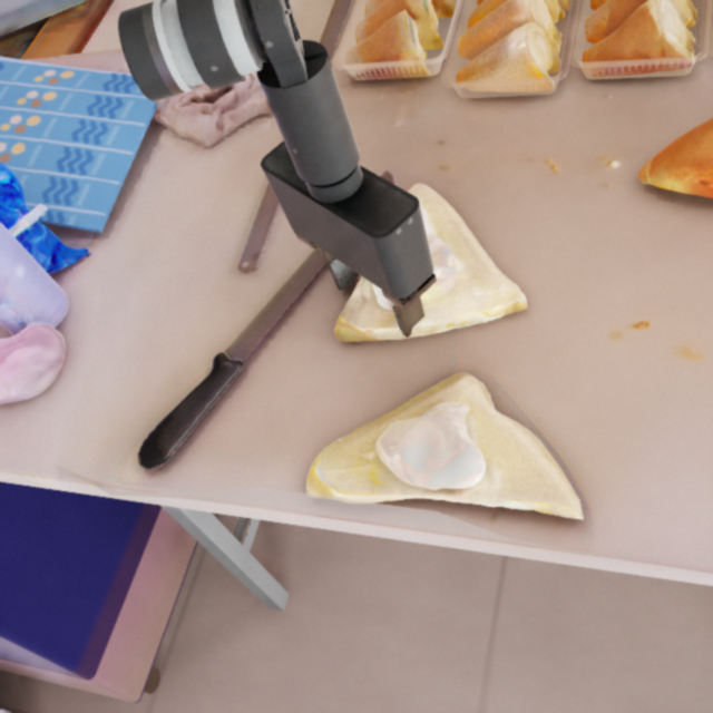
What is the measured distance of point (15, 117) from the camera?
988mm

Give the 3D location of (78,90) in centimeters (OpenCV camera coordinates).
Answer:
(-33.5, -32.0, 100.7)

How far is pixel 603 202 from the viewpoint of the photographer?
2.489 ft

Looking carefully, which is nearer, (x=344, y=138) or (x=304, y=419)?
(x=344, y=138)

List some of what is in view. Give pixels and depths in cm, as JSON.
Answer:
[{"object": "filled tray", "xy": [350, 40], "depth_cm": 95.7}, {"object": "bread knife", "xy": [222, 378], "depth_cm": 74.0}, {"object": "pastry", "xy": [529, 44], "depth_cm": 81.3}]

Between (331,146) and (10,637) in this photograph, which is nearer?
(331,146)

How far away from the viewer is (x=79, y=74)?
1.029 metres

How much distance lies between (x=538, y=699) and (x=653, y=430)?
3.010ft

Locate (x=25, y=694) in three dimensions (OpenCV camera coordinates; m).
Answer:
(-0.642, 0.655, 1.621)

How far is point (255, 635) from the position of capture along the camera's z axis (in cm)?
156.8

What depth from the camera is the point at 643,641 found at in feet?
4.557

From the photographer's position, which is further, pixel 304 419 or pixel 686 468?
pixel 304 419

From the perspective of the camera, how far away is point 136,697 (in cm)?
144.7

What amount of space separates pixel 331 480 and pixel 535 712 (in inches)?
36.48

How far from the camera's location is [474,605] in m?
1.494

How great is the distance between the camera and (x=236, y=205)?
88.6 centimetres

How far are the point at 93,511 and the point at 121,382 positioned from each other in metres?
0.591

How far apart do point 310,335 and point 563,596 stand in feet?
3.027
